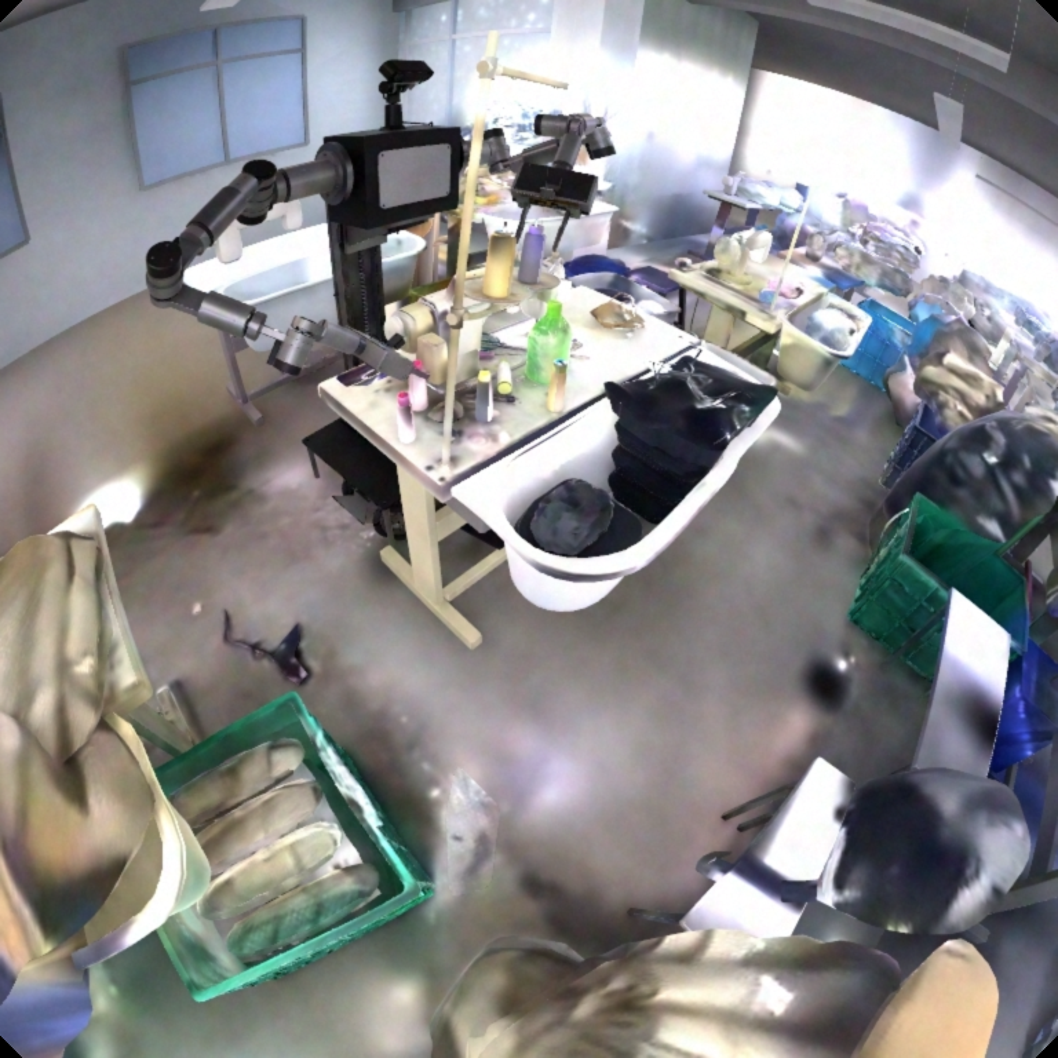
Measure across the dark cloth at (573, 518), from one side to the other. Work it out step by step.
Physical span ~ 13.6 cm
Edge pixels: (553, 491), (592, 543)
Span in pixels = sqrt((592 - 553)**2 + (543 - 491)**2) = 65 px
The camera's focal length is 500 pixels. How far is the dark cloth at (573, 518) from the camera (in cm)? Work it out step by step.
Distance = focal length * physical span / span in pixels = 500 * 13.6 / 65 = 104.6 cm
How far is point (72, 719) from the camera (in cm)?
48.5
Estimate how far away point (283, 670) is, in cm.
142.2
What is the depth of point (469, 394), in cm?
114.2
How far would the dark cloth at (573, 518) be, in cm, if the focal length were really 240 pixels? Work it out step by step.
Distance = focal length * physical span / span in pixels = 240 * 13.6 / 65 = 50.2 cm
